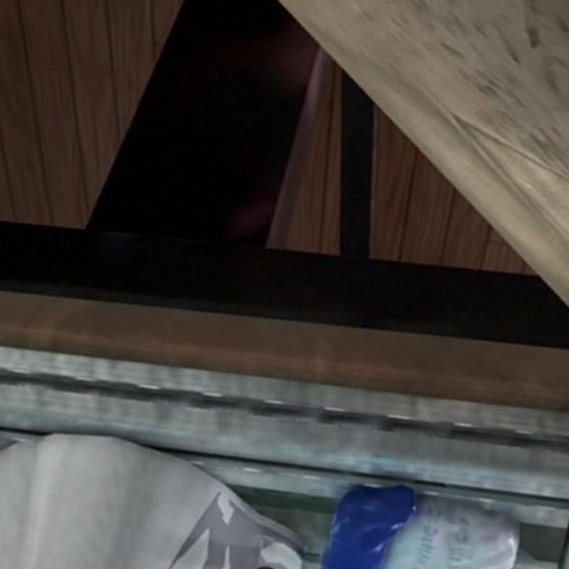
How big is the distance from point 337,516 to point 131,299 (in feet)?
0.472

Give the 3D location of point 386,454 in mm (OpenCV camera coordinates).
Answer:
(45, 75, 507)

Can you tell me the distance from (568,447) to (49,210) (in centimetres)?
128.2

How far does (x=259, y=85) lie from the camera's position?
79.5 cm

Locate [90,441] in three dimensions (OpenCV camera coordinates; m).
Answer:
(-0.089, 0.072, 0.528)

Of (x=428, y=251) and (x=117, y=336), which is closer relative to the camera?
(x=117, y=336)

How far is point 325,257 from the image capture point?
1.899 feet

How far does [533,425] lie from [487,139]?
0.219 m

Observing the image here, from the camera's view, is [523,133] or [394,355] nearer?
[523,133]

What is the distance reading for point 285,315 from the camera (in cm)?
55.1

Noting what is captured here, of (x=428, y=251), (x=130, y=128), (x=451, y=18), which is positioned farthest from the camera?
(x=428, y=251)

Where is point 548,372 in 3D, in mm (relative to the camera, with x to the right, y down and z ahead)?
(119, 40, 521)

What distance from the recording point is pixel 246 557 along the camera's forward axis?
53.8cm

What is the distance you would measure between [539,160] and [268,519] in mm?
277

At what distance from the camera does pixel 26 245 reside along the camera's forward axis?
591mm

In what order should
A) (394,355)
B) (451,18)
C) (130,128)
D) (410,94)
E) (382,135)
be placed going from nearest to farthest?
(451,18)
(410,94)
(394,355)
(130,128)
(382,135)

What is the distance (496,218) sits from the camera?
1.173 ft

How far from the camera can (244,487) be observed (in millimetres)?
585

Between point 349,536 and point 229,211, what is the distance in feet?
0.809

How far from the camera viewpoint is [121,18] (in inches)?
56.31

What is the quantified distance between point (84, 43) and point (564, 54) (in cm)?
122.9

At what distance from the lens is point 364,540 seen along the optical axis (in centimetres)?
52.7

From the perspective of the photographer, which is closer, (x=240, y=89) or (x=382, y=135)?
(x=240, y=89)
